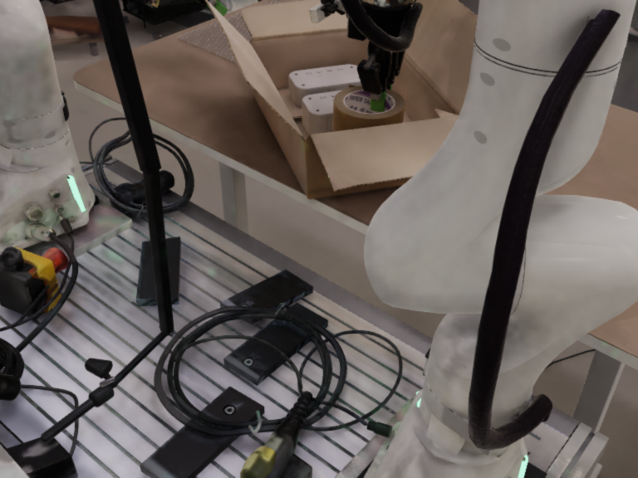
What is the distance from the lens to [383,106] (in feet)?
3.754

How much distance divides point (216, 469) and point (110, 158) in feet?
2.520

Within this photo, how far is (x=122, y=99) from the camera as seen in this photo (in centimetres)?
73.3

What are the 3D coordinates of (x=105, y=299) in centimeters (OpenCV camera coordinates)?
(-32.5, 9.3, 113.0)

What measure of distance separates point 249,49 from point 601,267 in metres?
0.790

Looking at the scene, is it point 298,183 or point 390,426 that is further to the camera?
point 298,183

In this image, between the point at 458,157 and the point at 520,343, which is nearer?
the point at 458,157

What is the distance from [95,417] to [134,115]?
1.400 feet

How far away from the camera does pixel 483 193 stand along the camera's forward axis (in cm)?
56.7

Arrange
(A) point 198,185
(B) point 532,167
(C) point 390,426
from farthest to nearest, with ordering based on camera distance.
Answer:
(A) point 198,185, (C) point 390,426, (B) point 532,167

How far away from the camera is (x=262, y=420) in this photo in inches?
37.56

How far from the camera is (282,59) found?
52.62 inches

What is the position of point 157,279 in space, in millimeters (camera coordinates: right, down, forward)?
(-197, 49, 899)

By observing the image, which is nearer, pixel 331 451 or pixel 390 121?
pixel 331 451

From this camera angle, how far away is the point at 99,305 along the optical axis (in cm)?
112.0

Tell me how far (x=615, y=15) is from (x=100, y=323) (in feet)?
2.794

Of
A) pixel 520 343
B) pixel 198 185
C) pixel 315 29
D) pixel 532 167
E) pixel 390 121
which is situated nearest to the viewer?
pixel 532 167

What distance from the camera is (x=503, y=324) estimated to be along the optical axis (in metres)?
0.496

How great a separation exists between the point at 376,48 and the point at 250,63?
7.52 inches

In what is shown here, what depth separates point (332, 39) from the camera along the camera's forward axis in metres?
1.341

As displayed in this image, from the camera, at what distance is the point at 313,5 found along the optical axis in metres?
1.392

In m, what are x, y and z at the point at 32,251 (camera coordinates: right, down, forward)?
(-0.460, 0.021, 1.193)

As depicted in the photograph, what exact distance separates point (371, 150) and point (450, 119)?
0.145m
